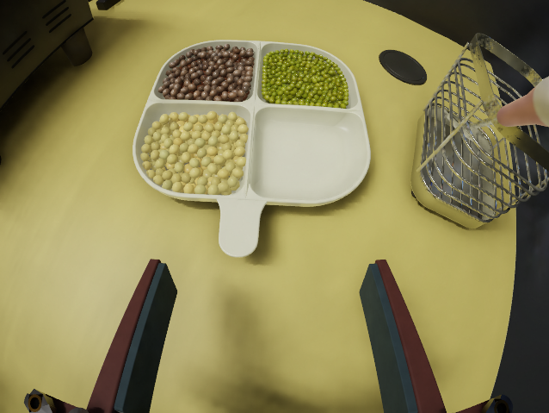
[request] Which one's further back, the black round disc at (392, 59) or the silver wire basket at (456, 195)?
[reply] black round disc
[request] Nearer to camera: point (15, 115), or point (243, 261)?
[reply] point (243, 261)
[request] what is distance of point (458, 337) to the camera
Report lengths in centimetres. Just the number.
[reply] 15
